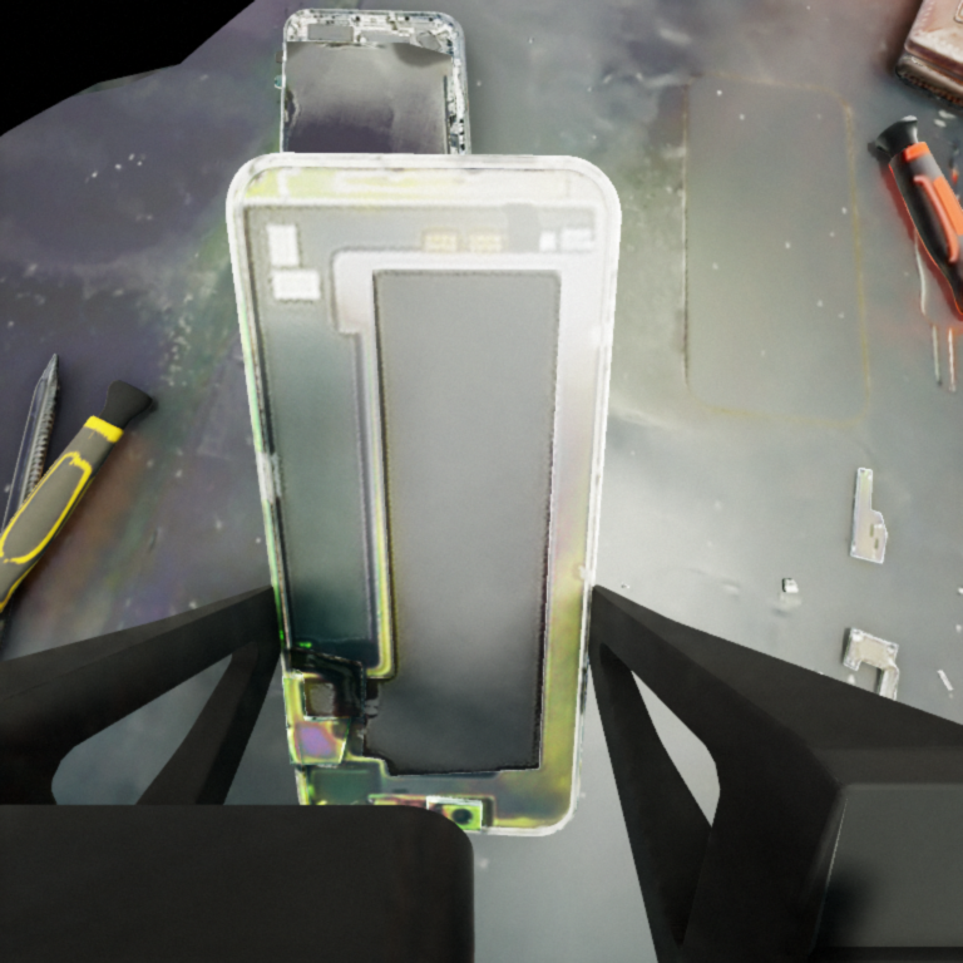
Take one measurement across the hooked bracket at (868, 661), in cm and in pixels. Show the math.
Physical size ≈ 2.2 cm
Endpoints: (845, 654), (898, 672)
Size in the image = √((898 − 845)² + (672 − 654)²) = 56 px
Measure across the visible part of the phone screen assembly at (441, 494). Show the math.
Physical size ≈ 7.6 cm
Endpoints: (260, 492), (600, 496)
Size in the image = √((600 − 260)² + (496 − 492)²) = 340 px
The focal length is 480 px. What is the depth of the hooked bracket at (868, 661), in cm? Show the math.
Distance = focal length × physical size / size in the image = 480 × 2.2 / 56 = 18.9 cm
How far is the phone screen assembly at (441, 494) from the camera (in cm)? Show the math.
Distance = focal length × physical size / size in the image = 480 × 7.6 / 340 = 10.7 cm
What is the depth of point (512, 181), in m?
0.091
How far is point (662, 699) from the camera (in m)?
0.072
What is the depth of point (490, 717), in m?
0.122
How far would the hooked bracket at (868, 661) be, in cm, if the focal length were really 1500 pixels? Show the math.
Distance = focal length × physical size / size in the image = 1500 × 2.2 / 56 = 58.9 cm
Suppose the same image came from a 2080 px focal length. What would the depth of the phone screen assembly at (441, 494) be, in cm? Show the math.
Distance = focal length × physical size / size in the image = 2080 × 7.6 / 340 = 46.5 cm
